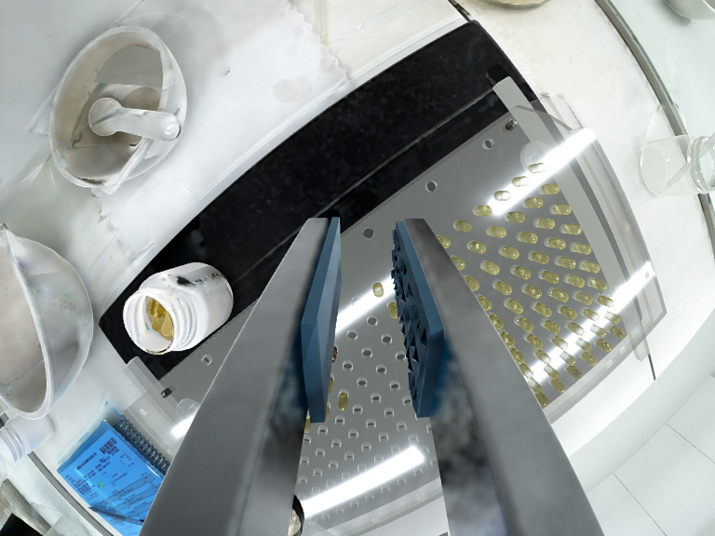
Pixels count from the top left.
From this vantage point, how far off is the white pestle at pixel (111, 114)?
Answer:
approx. 18.1cm
Tell me which of the point at (35, 450) and the open white bottle at pixel (193, 287) sits nearer to the lens.
Answer:
the open white bottle at pixel (193, 287)
The blue folder at pixel (99, 457) is how far from the camera?
Answer:
approx. 28.3cm
